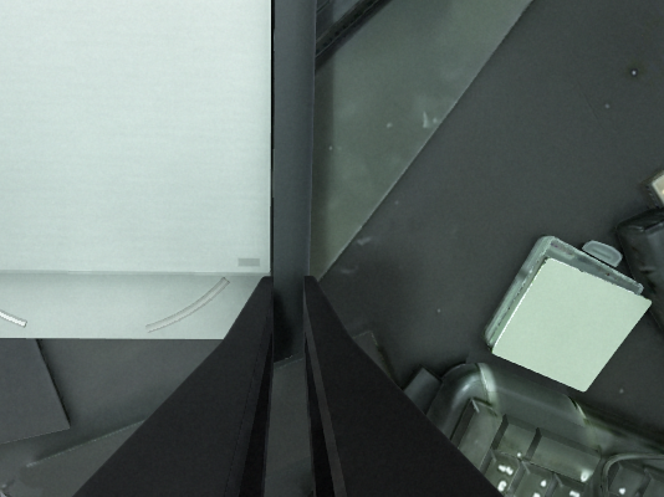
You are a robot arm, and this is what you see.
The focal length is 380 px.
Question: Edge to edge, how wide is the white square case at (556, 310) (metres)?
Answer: Something like 0.060m.

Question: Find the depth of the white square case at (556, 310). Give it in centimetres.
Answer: Roughly 18.5cm from the viewpoint.

